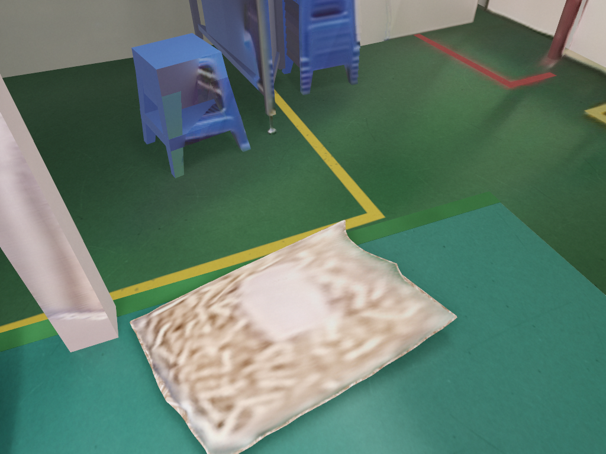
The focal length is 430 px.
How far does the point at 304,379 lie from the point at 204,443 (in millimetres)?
85

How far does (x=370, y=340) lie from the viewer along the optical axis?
35.8 centimetres

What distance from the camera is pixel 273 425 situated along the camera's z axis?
313 millimetres

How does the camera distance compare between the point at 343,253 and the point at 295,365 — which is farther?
the point at 343,253

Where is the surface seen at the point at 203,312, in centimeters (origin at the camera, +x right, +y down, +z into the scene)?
(-8.6, 7.4, 37.4)

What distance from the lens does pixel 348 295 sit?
38.3 cm

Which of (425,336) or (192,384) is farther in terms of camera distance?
(425,336)

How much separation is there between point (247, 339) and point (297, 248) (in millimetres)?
123

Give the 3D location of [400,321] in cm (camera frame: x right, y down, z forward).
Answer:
(8.4, 8.1, 36.9)

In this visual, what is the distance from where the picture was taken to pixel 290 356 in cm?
34.5

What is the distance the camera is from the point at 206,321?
14.42 inches

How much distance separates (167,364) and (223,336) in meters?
0.05

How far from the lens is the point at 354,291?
0.39 metres

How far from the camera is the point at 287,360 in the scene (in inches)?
13.49

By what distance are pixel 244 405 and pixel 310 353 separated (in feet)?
0.21

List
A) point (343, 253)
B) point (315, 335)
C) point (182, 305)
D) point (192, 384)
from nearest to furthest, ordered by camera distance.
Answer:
point (192, 384) → point (315, 335) → point (182, 305) → point (343, 253)

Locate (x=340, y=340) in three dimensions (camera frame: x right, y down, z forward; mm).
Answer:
(31, 94, 356)

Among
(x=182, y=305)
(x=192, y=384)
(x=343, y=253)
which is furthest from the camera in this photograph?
(x=343, y=253)

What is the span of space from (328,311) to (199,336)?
0.357ft

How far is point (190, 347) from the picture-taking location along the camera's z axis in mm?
352

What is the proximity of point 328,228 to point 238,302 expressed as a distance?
148 millimetres

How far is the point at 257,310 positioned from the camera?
36.4 cm

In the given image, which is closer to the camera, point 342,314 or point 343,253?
point 342,314
